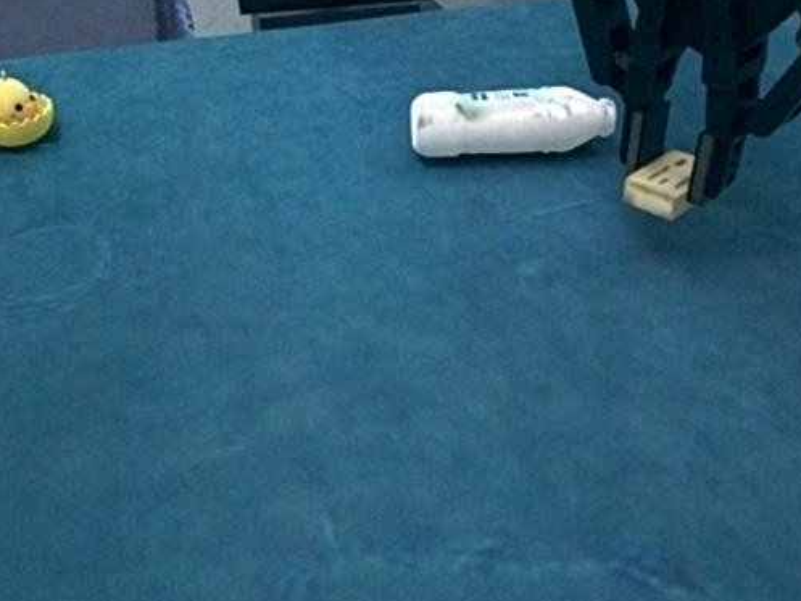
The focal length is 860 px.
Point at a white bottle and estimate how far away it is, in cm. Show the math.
Pixel: (574, 120)
Edge pixels: (411, 124), (615, 117)
Apparent size = √((615 - 411)² + (124 - 117)²) = 204 px
Real size ≈ 12.0 cm
Depth = focal length · real size / apparent size = 860 · 12.0 / 204 = 50.6 cm
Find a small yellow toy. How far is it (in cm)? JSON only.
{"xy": [13, 108], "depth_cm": 52.1}
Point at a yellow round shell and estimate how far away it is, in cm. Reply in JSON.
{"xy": [31, 128], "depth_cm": 52.4}
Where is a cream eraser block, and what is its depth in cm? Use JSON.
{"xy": [658, 192], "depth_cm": 39.9}
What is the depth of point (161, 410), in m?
0.34
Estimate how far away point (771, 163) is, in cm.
50.4
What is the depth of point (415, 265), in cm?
42.4
